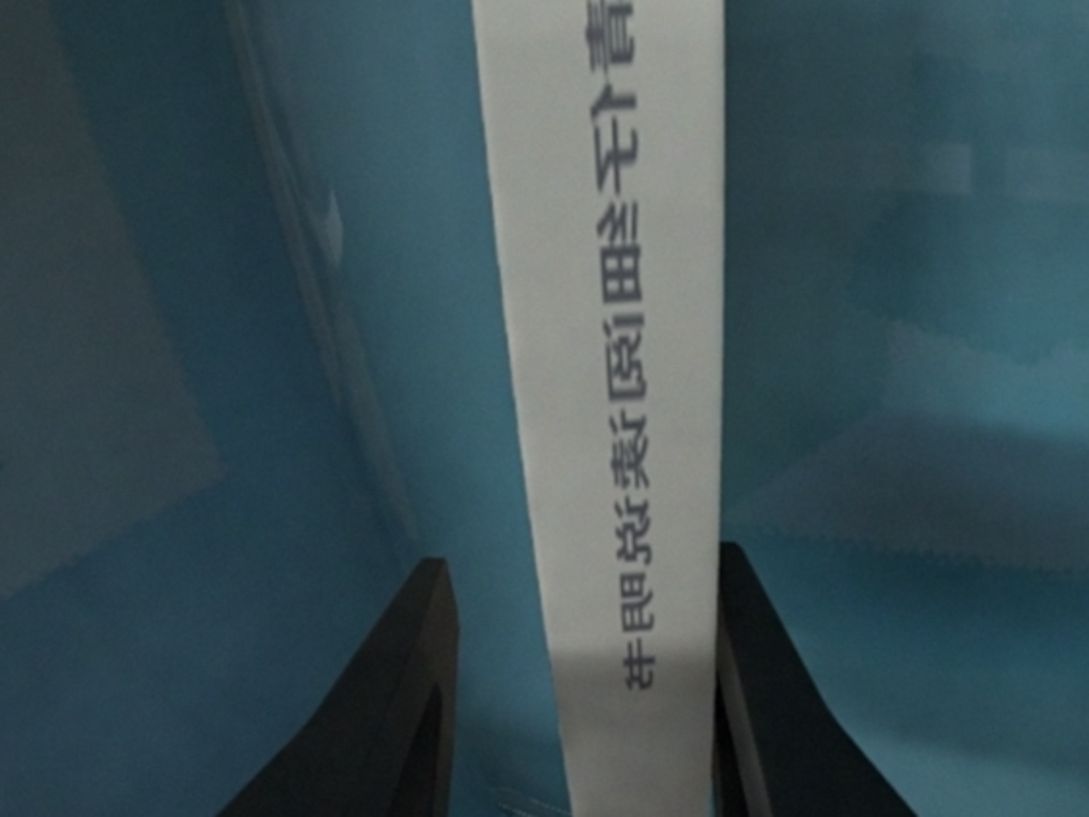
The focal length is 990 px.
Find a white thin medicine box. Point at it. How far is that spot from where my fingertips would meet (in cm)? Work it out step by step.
Where the fingertips would meet: at (578, 579), depth ~ 12.2 cm
White thin medicine box: at (626, 290), depth ~ 7.5 cm
Forward = object depth - fingertip depth = 7.5 - 12.2 = -4.7 cm
Right of the fingertips ~ 0.6 cm
Down from the fingertips ~ -3.0 cm
Distance = sqrt(forward**2 + right**2 + down**2) = sqrt((-4.7)**2 + 0.6**2 + (-3.0)**2) = 5.6 cm
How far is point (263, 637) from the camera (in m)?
0.18
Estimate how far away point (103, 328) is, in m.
0.14
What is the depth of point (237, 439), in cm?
16.8
